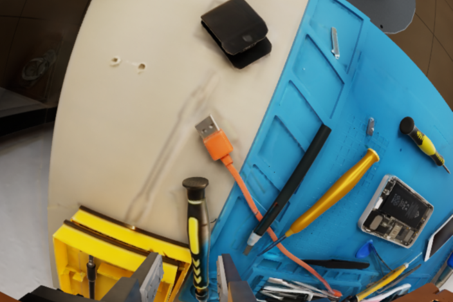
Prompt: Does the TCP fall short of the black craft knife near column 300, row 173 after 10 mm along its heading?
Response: yes

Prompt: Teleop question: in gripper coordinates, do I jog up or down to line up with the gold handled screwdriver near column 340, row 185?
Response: up

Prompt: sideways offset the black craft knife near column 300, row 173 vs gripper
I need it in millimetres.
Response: 73 mm to the right

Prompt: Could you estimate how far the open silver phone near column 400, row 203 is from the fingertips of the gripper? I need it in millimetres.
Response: 207 mm

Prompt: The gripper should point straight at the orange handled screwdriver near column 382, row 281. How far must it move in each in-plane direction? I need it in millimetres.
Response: 223 mm to the right, 86 mm down

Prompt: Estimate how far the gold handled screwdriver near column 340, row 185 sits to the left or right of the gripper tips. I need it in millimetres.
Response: 110 mm to the right

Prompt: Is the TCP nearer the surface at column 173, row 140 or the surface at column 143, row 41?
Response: the surface at column 173, row 140

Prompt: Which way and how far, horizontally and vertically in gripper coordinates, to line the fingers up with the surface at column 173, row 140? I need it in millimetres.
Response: 13 mm to the left, 74 mm up

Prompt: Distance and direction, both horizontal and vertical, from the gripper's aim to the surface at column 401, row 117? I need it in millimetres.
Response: 182 mm to the right, 98 mm up

